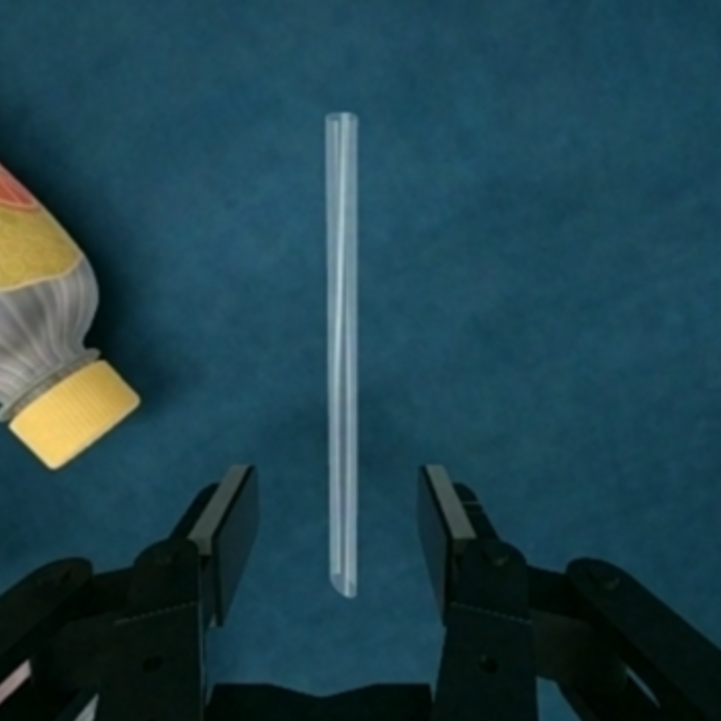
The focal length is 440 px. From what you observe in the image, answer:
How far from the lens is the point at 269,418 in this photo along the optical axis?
0.176m

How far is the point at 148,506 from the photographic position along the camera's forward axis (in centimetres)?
18.3

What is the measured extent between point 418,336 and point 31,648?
5.30 inches

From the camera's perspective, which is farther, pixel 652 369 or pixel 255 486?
pixel 652 369

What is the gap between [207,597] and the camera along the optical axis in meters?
0.096

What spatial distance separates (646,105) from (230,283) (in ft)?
0.531

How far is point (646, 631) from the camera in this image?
0.073 metres

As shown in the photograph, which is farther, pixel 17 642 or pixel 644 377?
pixel 644 377

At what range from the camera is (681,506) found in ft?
0.621

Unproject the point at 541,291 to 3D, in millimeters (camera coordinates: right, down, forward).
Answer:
(68, -27, 166)

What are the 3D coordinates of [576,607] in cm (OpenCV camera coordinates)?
(3.9, 4.4, 8.3)

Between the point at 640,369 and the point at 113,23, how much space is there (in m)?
0.229

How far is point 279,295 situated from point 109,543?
0.418 feet

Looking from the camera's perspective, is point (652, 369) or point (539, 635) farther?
point (652, 369)

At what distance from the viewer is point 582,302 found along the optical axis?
0.550ft

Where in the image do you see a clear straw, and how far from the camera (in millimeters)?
(345, 218), 148 millimeters

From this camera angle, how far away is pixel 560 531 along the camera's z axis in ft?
0.625

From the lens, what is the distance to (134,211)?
0.511 ft
